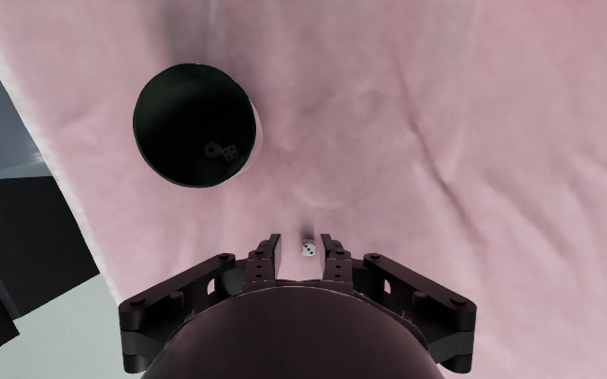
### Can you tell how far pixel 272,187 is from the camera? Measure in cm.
23.1 cm from the camera.

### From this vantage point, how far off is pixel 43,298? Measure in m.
Depth: 0.266 m.

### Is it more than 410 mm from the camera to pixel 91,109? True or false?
false

